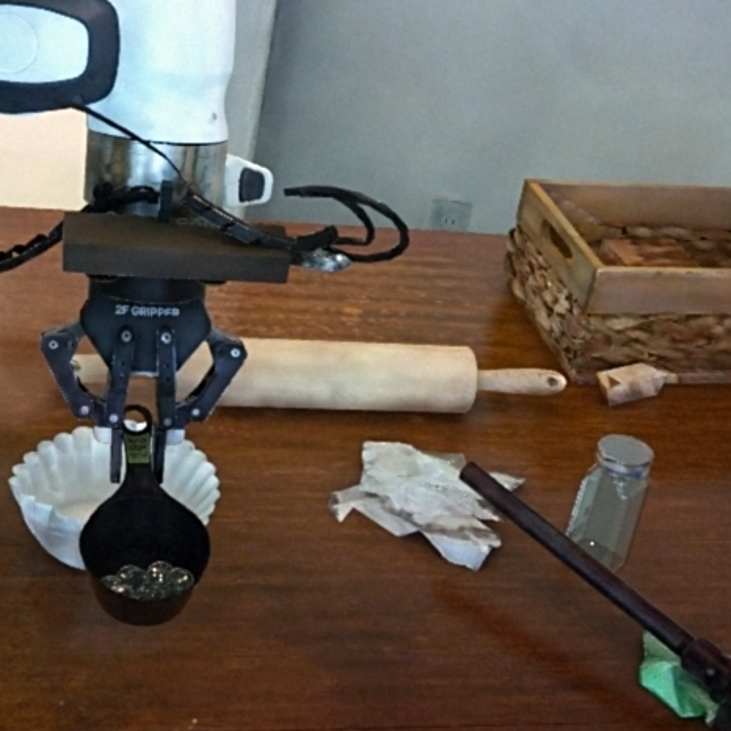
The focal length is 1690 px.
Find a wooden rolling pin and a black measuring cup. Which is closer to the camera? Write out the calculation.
Wooden rolling pin: at (449, 369), depth ~ 146.8 cm
Black measuring cup: at (143, 541), depth ~ 109.5 cm
Depths: 109.5 < 146.8
Closer to the camera: black measuring cup
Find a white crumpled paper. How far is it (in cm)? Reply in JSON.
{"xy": [388, 496], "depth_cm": 132.6}
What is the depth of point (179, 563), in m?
1.093
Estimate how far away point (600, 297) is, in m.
1.549
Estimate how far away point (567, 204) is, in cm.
170.3
